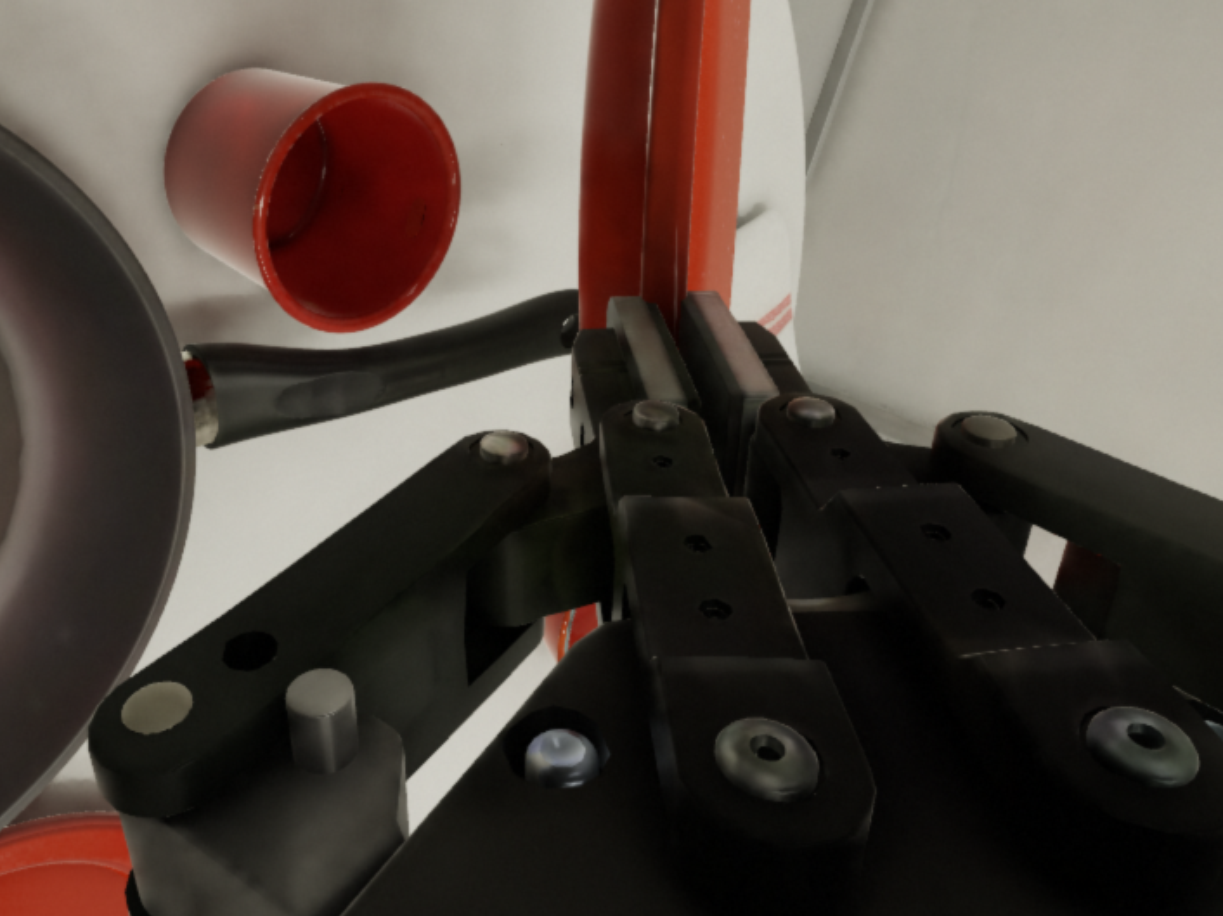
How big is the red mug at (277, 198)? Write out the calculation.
Physical size ≈ 11.3 cm
Endpoints: (164, 185), (457, 219)
Size in pixels = √((457 - 164)² + (219 - 185)²) = 295 px
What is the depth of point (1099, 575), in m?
0.109
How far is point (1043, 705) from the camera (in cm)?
7.3
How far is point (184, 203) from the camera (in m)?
0.402
